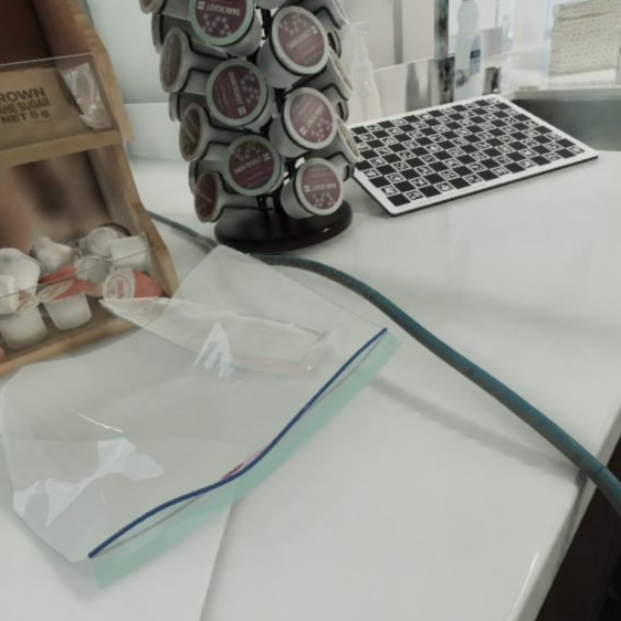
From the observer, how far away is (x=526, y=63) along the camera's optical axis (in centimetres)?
165.4

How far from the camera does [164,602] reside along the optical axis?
180mm

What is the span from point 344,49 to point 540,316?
758 mm

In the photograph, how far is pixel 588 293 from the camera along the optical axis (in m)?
0.324

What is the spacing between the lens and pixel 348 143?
0.452 metres

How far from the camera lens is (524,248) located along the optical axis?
0.399 m

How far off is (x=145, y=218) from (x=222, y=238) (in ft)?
0.361

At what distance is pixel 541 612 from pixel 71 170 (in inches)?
19.95

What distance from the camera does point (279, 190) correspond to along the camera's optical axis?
0.494m

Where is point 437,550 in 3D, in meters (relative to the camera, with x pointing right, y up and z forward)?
(0.049, -0.092, 0.183)

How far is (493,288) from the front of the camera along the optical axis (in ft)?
1.141

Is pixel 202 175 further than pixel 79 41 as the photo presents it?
Yes

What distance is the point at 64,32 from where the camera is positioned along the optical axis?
35.1 cm

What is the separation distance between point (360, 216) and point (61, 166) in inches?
11.65

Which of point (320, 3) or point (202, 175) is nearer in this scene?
point (320, 3)

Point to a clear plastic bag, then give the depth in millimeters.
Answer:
(190, 390), 255 millimeters

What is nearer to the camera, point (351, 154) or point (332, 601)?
point (332, 601)

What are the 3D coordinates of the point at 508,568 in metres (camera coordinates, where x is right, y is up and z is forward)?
(0.073, -0.093, 0.173)
